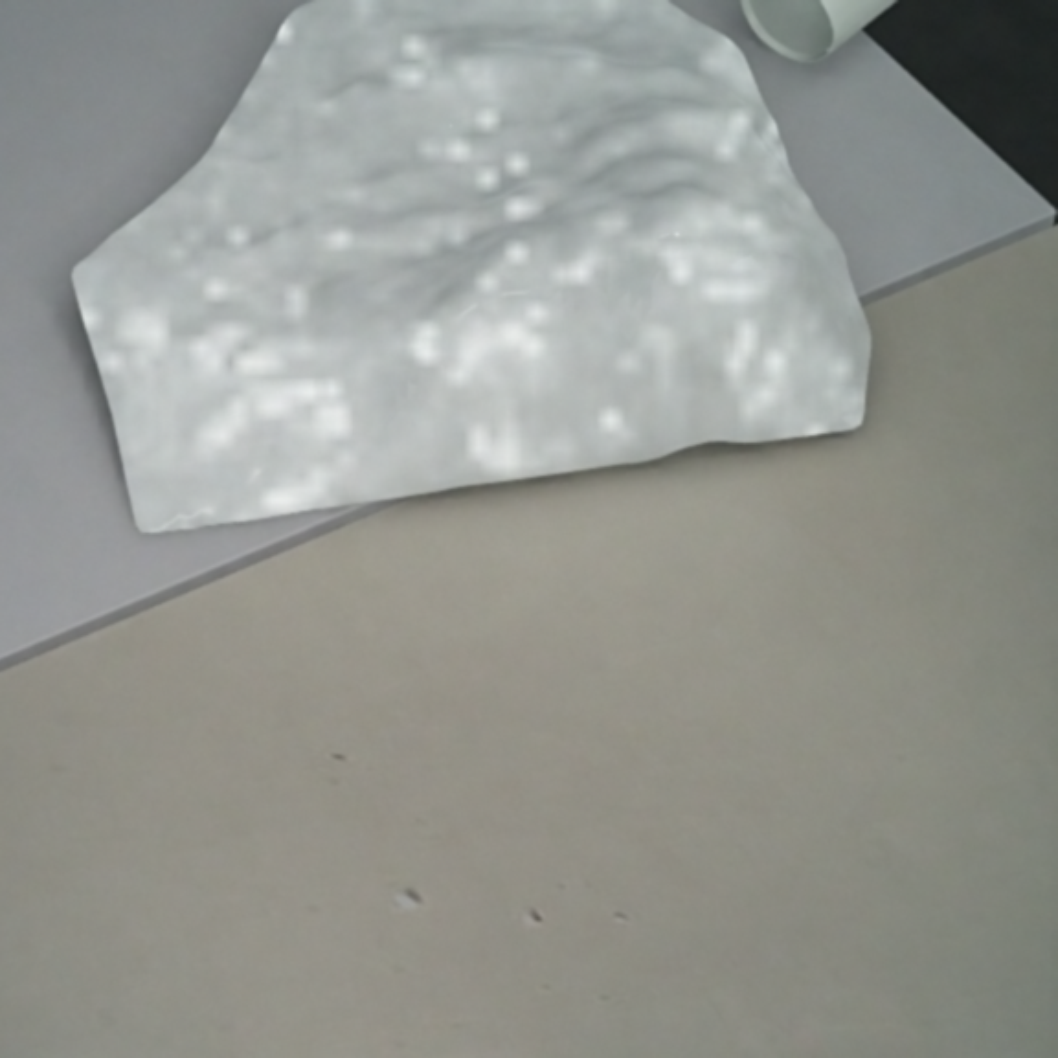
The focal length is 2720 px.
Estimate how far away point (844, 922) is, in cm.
95.5
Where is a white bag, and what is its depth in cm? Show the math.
Pixel: (428, 265)
Edges: (75, 291), (798, 183)
Apparent size = √((798 − 75)² + (291 − 183)²) = 731 px
True size ≈ 30.6 cm
Depth = focal length × true size / apparent size = 2720 × 30.6 / 731 = 113.9 cm
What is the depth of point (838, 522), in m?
1.079
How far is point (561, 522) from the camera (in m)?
1.085
